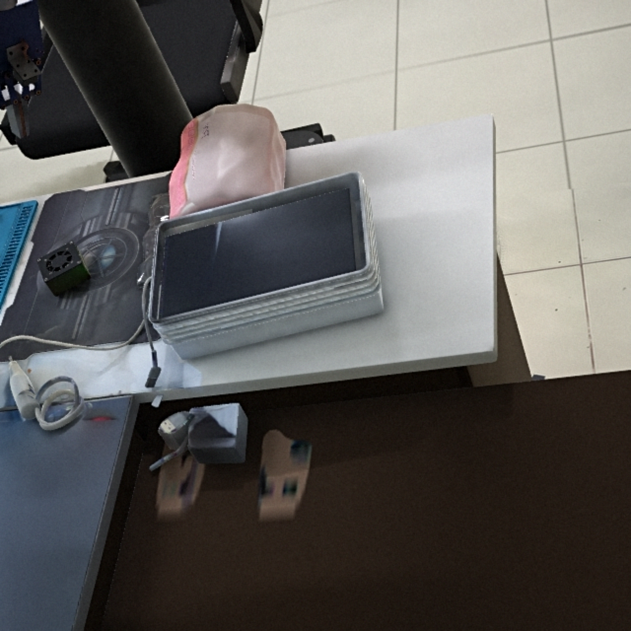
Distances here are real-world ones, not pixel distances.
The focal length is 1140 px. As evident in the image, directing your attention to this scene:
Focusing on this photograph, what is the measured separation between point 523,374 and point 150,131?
793mm

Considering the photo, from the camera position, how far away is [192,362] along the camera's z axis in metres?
1.383

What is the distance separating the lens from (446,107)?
9.471ft

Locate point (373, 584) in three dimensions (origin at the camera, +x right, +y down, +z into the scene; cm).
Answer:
(5.9, 27.3, 116.4)

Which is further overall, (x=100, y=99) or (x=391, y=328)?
(x=100, y=99)

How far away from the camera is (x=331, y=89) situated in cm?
309.1

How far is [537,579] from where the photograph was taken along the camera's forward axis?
1112mm

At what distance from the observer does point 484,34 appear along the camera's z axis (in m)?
3.044

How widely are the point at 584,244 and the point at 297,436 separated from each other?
129.7 cm

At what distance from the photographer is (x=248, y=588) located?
47.50 inches

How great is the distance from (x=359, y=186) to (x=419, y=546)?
0.462m

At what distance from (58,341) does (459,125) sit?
0.599 metres

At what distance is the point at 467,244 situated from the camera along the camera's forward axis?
4.502ft

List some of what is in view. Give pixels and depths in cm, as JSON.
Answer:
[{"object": "pink package", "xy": [234, 156], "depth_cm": 147.1}, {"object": "cable", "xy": [155, 375], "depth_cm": 136.2}]

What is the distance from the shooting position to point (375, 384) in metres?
1.347

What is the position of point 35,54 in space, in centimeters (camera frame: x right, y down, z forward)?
(-36.1, -33.5, 147.1)

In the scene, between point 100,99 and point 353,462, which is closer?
point 353,462

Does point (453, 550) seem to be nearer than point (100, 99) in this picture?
Yes
